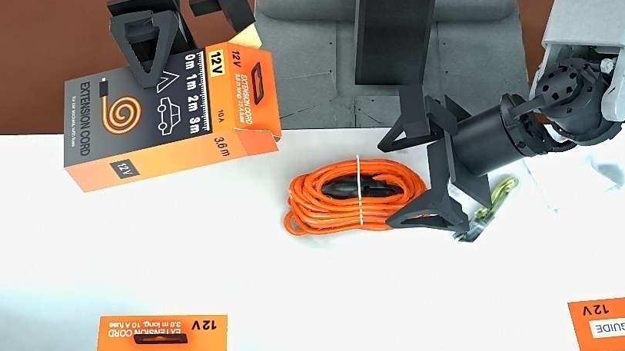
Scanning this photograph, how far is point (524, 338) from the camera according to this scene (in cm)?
97.9

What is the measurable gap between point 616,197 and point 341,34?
871 millimetres

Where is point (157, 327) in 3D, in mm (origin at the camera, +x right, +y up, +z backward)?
(-126, -123, -800)

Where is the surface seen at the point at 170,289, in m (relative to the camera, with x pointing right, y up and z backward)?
(-0.145, -0.117, -1.005)

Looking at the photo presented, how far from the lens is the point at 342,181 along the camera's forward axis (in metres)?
1.03

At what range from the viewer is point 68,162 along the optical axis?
934 millimetres

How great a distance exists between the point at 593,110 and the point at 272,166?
1.177 ft

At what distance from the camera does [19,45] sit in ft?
7.04

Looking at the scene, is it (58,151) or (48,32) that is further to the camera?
(48,32)

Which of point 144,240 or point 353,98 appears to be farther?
point 353,98

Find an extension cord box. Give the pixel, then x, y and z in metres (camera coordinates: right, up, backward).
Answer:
(103, 130), at (-0.201, 0.043, -0.944)

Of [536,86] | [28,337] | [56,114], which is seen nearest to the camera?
[536,86]

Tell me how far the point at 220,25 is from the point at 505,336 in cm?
135.1

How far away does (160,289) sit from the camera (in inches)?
39.60

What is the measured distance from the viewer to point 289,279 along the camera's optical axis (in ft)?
3.32

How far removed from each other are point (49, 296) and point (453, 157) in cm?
42.9

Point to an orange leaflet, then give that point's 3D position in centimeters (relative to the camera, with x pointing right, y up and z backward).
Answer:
(617,323), at (30.0, -14.6, -98.5)

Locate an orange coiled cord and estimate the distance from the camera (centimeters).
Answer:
(372, 201), 101.6 centimeters

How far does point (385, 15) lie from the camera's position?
1.62m

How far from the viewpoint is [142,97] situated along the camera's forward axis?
0.95 meters
